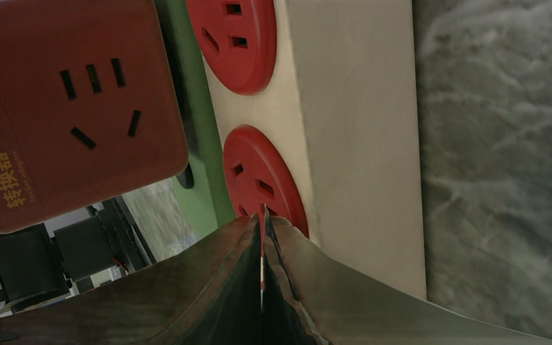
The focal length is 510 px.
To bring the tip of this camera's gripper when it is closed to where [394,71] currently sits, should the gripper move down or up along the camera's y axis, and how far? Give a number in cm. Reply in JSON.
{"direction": "up", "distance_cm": 2.4}

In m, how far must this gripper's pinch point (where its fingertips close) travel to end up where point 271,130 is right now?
0.017

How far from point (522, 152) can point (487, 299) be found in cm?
3.8

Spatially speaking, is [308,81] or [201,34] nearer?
[308,81]

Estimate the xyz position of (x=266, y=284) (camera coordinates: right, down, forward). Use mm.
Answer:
(-2, 21, 94)

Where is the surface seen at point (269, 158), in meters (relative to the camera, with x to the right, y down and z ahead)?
(-0.001, -0.003, 0.108)

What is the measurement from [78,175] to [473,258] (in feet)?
0.327

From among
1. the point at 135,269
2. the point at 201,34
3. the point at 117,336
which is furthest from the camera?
the point at 135,269

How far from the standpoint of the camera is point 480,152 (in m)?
0.099

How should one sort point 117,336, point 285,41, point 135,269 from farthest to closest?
1. point 135,269
2. point 285,41
3. point 117,336

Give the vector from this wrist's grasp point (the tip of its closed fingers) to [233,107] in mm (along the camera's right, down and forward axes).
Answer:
(-7, -19, 25)

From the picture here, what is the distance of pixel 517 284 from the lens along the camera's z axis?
0.102 meters

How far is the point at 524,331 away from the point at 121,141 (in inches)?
4.19

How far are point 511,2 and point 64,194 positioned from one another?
0.369 ft

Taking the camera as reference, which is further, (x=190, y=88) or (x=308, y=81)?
(x=190, y=88)

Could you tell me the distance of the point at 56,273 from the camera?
21.51 inches

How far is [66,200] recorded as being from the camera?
13.6cm

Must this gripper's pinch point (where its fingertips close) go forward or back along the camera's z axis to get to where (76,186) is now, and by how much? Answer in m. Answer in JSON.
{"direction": "forward", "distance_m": 0.039}

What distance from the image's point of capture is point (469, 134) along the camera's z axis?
0.100 m

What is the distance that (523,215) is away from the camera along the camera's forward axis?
9.5 cm

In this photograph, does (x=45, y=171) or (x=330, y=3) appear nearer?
(x=330, y=3)

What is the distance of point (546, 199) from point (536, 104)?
1.7 cm

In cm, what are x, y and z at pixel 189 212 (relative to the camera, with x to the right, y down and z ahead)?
(-3.3, 1.5, 19.6)

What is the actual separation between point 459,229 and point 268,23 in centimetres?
6.0

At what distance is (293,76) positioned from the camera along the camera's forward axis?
0.093 meters

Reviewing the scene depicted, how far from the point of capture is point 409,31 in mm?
101

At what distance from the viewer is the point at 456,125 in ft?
0.335
